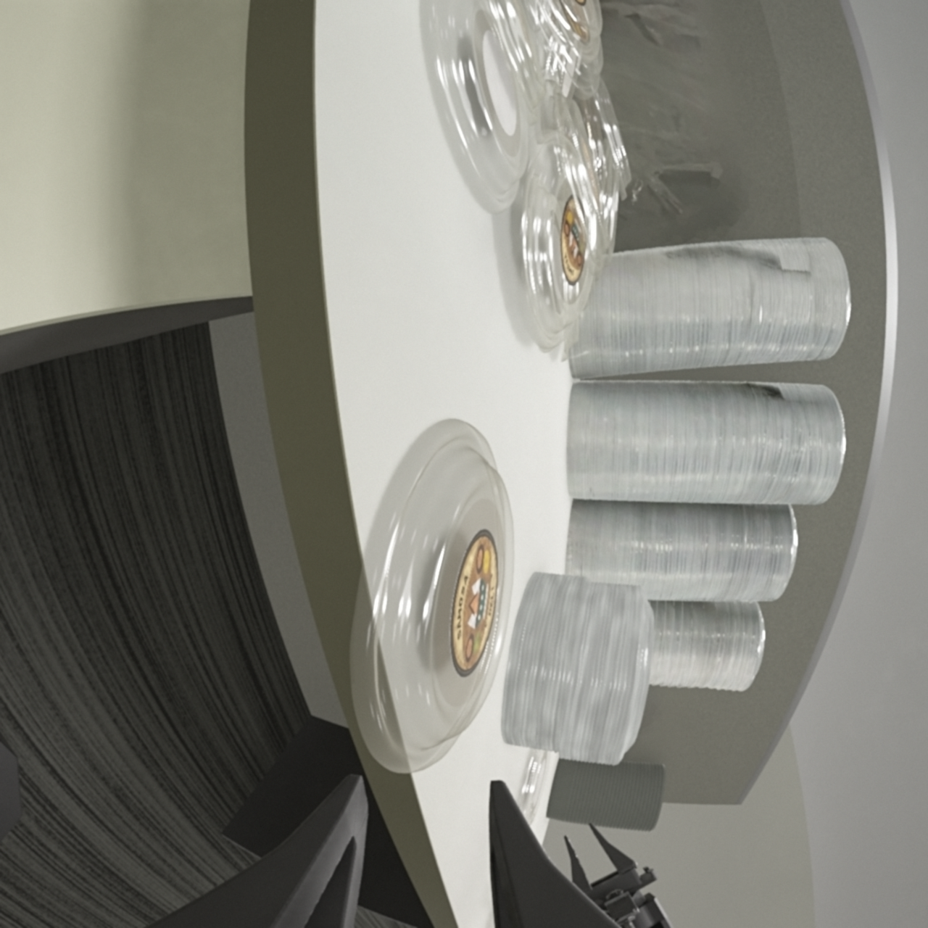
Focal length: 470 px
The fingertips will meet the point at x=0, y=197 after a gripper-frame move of 157 mm to the left, 170 mm up and 33 mm forward.
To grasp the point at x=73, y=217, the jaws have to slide left.
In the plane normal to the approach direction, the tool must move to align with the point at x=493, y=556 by 22 mm to the right and 10 mm up.
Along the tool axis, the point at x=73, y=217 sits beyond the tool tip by 66 mm.
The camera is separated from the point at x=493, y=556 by 214 mm.
